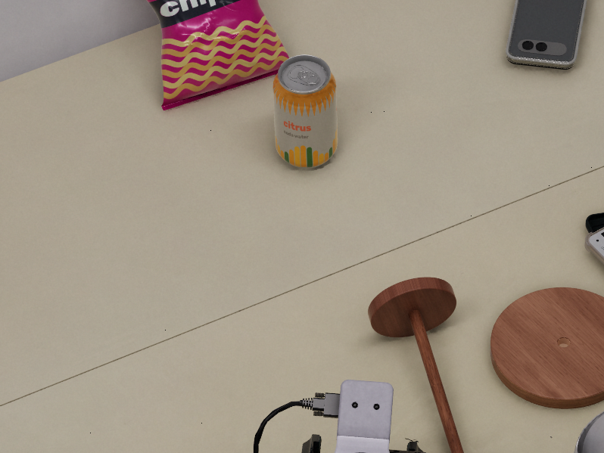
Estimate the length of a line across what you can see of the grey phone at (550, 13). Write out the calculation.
Physical size: about 7.6 cm
Opposite edges: (514, 7), (583, 20)
Size in pixels = sqrt((583 - 514)^2 + (20 - 7)^2) = 70 px
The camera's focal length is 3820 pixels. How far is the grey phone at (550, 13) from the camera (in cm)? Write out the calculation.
Distance = focal length * physical size / size in pixels = 3820 * 7.6 / 70 = 414.7 cm
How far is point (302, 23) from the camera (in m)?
4.106
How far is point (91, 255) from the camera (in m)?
3.878
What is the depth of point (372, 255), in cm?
388.3
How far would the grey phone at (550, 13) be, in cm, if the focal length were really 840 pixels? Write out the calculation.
Distance = focal length * physical size / size in pixels = 840 * 7.6 / 70 = 91.2 cm
